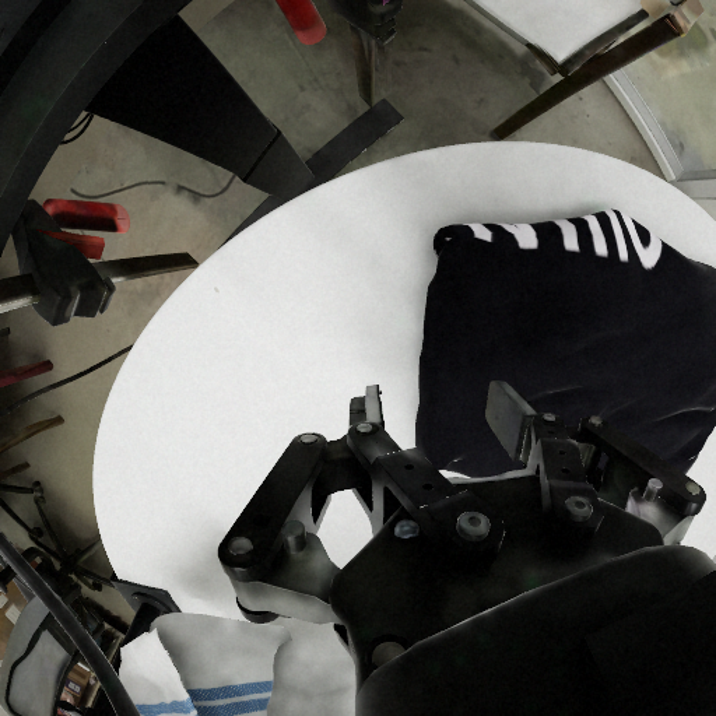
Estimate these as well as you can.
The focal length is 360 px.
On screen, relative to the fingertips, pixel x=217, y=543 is lower.
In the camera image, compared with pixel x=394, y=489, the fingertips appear higher.
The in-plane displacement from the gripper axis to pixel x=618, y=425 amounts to 14.9cm right and 3.9cm down.
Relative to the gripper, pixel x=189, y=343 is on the left.
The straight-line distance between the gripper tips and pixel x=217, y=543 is 23.6cm.
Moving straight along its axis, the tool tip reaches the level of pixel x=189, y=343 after 5.4cm.
